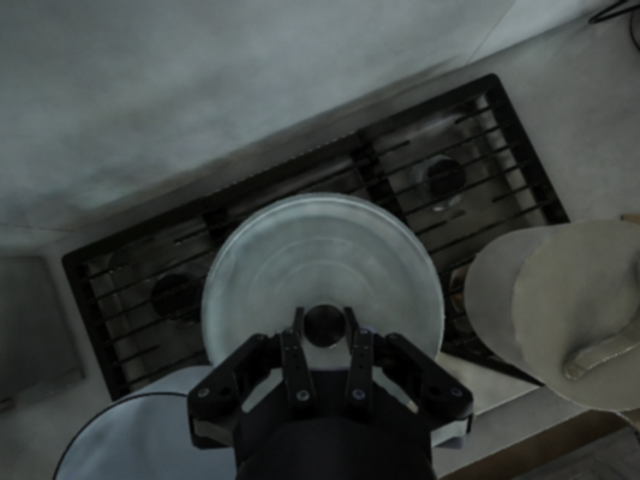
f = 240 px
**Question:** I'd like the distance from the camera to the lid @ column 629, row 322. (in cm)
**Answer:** 23.4 centimetres

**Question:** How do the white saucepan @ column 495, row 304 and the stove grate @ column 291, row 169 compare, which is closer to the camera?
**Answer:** the white saucepan

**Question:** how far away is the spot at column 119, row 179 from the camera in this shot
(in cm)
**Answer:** 34.0 centimetres

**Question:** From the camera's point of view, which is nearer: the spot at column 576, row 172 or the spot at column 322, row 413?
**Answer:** the spot at column 322, row 413

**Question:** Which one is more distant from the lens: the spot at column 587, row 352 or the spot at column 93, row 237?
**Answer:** the spot at column 93, row 237

